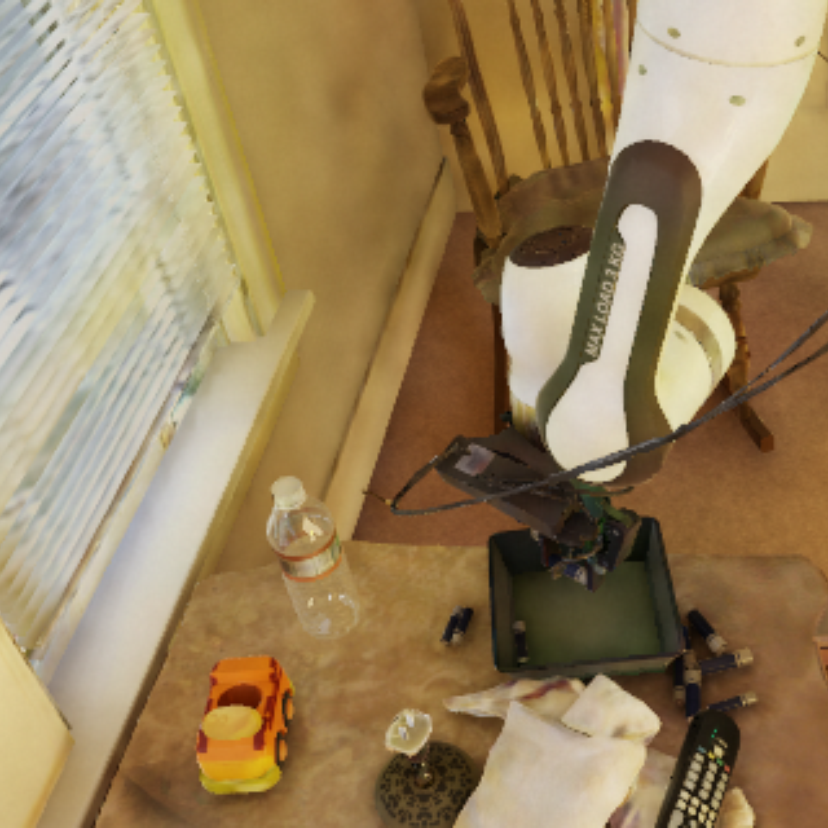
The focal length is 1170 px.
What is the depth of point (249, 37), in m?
1.652
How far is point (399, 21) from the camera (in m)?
2.384
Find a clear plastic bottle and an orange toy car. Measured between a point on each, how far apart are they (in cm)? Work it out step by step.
Clear plastic bottle: at (335, 588), depth ≈ 112.4 cm
Orange toy car: at (249, 720), depth ≈ 104.0 cm
Difference across the image ≈ 12.5 cm
Depth difference = 112.4 - 104.0 = 8.4 cm
Straight-line distance = √(difference across the image² + depth difference²) = √(12.5² + 8.4²) = 15.1 cm
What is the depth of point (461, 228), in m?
2.781
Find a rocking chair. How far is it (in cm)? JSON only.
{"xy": [438, 86], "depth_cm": 183.1}
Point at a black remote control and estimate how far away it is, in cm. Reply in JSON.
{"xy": [710, 751], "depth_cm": 95.9}
